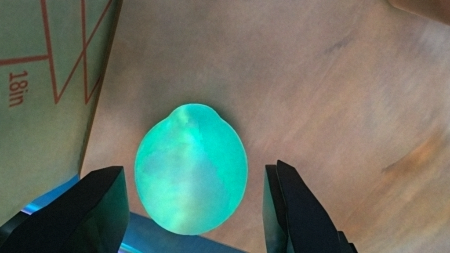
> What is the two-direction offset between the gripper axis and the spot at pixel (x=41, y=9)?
left 4.5 cm, up 6.4 cm
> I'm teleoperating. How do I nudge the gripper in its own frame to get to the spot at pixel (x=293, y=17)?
right 4.0 cm, up 5.9 cm, forward 3.4 cm
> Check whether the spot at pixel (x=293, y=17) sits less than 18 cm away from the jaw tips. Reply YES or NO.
YES
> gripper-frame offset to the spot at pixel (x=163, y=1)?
left 1.4 cm, up 6.4 cm, forward 3.9 cm
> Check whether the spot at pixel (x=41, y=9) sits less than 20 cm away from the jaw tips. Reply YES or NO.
YES
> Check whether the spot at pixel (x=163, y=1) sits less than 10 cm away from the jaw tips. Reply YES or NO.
YES
